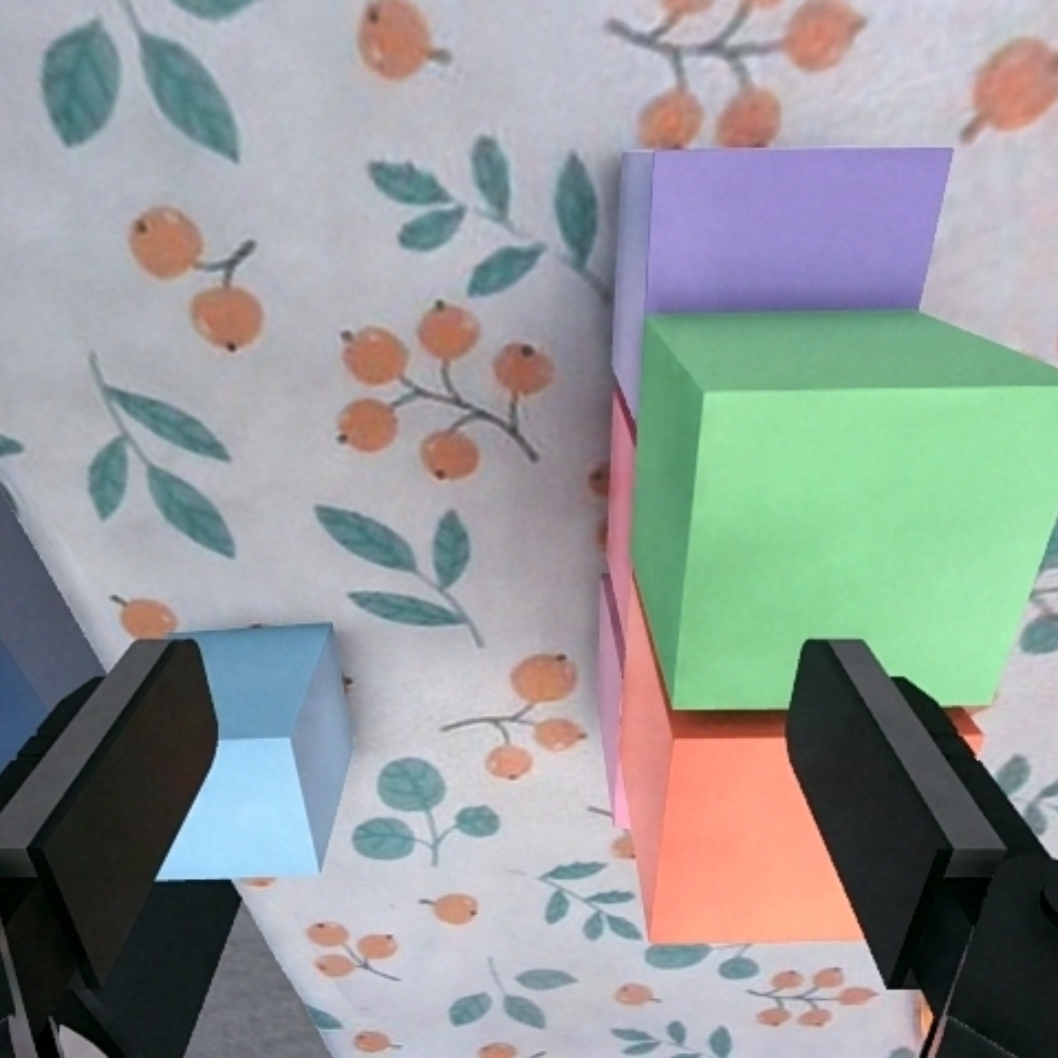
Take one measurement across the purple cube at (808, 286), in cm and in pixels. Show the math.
True size ≈ 8.5 cm
Edge pixels: (614, 286), (922, 286)
Apparent size = 922 − 614 = 308 px
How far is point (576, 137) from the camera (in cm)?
23.9
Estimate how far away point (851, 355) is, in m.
0.152
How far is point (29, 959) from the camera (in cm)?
7.2
